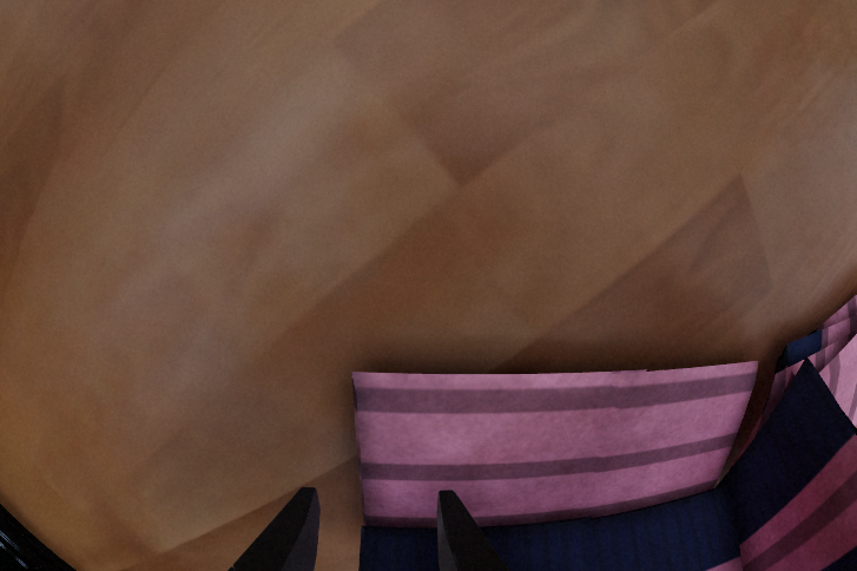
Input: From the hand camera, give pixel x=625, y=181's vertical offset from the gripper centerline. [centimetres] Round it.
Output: Up: 9 centimetres.
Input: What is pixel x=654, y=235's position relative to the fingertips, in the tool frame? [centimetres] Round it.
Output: Right: 7 centimetres, up: 7 centimetres, forward: 1 centimetre.
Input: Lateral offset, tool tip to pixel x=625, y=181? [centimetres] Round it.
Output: Right: 6 centimetres.
